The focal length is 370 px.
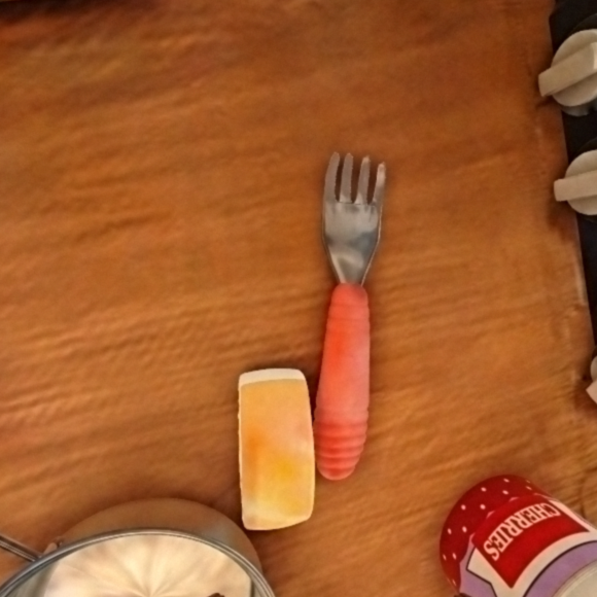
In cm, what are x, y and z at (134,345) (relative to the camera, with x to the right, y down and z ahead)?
(-6.1, 1.8, 14.6)

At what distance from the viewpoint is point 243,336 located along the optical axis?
0.497 feet

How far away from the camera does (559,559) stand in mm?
124

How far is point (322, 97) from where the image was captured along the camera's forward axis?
149 millimetres

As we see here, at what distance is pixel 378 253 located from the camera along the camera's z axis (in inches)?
6.19

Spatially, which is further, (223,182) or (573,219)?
(573,219)

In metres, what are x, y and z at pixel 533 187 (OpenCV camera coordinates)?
(0.113, -0.053, 0.166)

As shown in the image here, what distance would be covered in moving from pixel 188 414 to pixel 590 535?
6.37 inches

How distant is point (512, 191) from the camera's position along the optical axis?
165 millimetres

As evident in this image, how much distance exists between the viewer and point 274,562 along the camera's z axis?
6.29 inches

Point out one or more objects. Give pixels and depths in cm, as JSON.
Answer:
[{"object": "utensil", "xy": [353, 224], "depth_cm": 15.2}, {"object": "stove knob", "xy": [578, 85], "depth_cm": 14.7}]

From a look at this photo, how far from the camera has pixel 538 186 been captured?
167 millimetres

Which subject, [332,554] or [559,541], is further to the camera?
[332,554]

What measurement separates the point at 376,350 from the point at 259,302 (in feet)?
0.180

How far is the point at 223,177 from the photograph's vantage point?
0.479 ft

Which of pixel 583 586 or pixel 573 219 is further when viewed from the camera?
pixel 573 219

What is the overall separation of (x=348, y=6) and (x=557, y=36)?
3.89 inches

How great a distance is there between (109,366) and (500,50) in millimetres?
213
